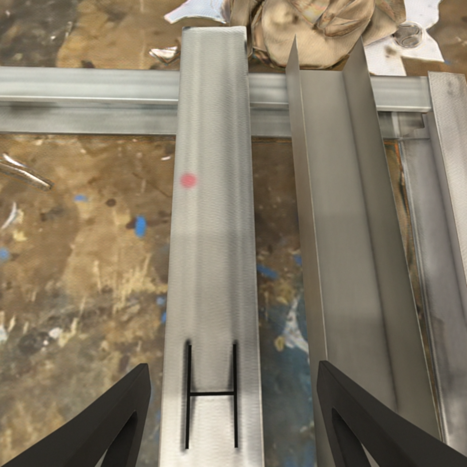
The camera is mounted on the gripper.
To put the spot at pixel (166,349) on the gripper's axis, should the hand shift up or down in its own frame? down
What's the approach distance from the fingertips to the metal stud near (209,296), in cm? 5
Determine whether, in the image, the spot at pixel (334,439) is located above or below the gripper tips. Below
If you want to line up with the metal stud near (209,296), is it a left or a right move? left
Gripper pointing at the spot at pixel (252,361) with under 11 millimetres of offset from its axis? No
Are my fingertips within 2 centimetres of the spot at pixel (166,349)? No
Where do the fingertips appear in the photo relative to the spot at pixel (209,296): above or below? Below
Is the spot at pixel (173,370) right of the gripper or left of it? left
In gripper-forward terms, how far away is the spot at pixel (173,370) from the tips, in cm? 3
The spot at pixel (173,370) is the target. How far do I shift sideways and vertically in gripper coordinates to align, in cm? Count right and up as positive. (-3, -3)
